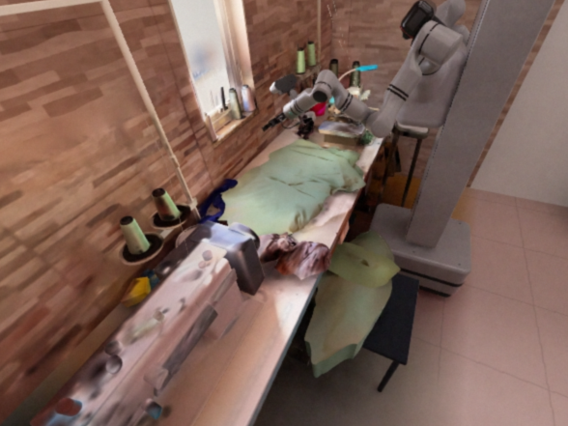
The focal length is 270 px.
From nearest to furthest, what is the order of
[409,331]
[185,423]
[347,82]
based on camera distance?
[185,423] → [409,331] → [347,82]

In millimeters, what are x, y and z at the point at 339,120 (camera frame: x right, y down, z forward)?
(285, -473, 1360)

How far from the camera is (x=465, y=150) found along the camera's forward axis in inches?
39.48

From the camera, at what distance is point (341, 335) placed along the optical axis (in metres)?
0.798

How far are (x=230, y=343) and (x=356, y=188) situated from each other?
0.724 metres

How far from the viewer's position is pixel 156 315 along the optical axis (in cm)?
53.7

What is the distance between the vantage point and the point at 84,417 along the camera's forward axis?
0.437 meters

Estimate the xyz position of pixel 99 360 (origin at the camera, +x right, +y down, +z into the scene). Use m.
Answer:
(-0.341, 0.275, 0.503)

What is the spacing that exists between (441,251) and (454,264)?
8.7 centimetres

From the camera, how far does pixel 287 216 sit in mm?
953

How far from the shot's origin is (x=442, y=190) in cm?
114.5

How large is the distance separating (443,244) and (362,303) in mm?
830

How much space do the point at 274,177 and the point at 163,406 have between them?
84.9 centimetres

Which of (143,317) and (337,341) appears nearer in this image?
(143,317)

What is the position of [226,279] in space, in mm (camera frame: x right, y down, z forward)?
(-141, 164, 660)

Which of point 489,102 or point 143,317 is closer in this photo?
point 143,317

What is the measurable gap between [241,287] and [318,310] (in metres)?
0.267

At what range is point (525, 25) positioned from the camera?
733 mm

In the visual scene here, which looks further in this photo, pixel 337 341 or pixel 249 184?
pixel 249 184

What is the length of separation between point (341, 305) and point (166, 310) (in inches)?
20.65

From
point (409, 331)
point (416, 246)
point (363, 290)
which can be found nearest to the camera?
point (363, 290)

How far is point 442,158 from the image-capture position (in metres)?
1.060

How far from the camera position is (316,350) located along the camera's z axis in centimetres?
77.9
